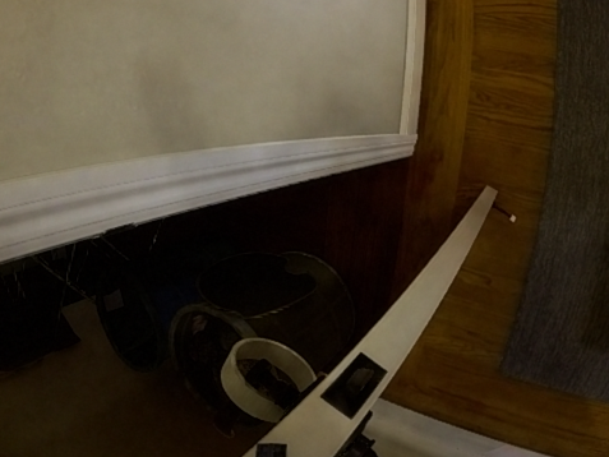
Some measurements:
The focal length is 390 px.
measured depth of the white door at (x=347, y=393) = 228 mm
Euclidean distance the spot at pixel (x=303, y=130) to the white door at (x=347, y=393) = 442 mm
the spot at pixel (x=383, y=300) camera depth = 1255 mm
